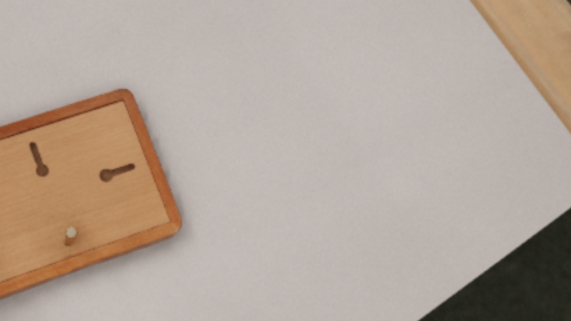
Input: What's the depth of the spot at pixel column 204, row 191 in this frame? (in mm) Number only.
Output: 859
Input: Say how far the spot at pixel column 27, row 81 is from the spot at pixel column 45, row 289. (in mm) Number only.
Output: 165
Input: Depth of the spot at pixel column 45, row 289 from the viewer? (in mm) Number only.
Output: 810
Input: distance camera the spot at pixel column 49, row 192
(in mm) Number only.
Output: 810
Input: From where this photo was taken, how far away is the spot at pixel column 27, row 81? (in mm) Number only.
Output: 851
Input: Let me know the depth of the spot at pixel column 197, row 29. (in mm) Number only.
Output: 895
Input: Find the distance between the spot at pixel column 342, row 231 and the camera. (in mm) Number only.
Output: 876
